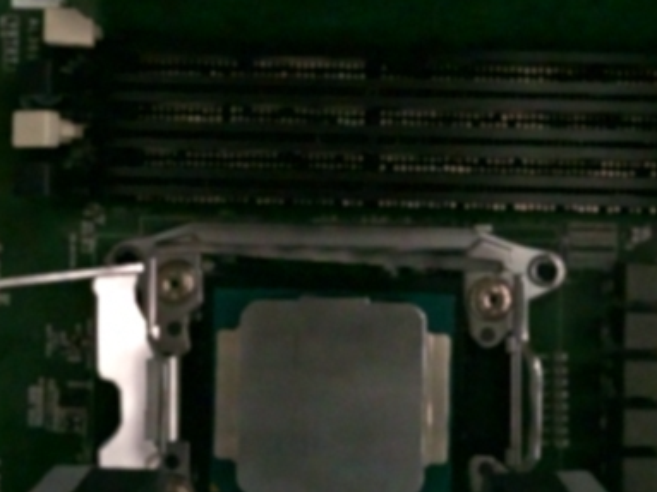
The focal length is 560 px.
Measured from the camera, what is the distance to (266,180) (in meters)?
0.127

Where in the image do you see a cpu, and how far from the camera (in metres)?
(366, 359), 0.125 metres

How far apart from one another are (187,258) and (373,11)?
67 mm

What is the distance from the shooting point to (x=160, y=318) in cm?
13.0

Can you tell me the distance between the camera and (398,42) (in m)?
0.116

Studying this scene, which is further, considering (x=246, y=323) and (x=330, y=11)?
(x=246, y=323)

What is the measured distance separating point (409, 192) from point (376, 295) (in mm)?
24

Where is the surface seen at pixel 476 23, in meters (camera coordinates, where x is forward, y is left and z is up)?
(0.105, -0.030, 0.045)

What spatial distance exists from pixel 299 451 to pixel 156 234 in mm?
58

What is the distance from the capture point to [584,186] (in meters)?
0.120

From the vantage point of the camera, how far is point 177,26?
0.113 meters

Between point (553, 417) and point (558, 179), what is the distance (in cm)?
5.6

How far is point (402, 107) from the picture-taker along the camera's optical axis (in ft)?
0.391

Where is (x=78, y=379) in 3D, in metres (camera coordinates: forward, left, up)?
(0.138, 0.057, -0.029)

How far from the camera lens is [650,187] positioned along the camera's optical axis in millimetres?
119

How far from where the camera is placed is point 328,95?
0.120 meters
